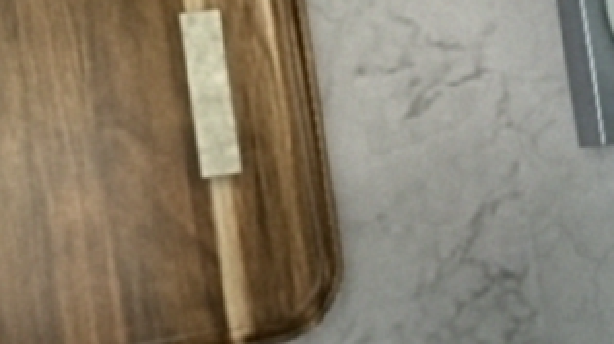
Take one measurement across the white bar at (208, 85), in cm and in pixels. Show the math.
Real size ~ 12.2 cm
Edge pixels: (198, 12), (221, 174)
Size in pixels = sqrt((221 - 198)**2 + (174 - 12)**2) = 164 px
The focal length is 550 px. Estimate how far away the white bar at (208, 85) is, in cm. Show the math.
Depth = focal length * real size / size in pixels = 550 * 12.2 / 164 = 40.9 cm
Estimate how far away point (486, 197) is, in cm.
46.4
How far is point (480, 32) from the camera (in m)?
0.468
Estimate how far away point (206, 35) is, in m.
0.412
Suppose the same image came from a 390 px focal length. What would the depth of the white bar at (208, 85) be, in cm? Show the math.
Depth = focal length * real size / size in pixels = 390 * 12.2 / 164 = 29.0 cm
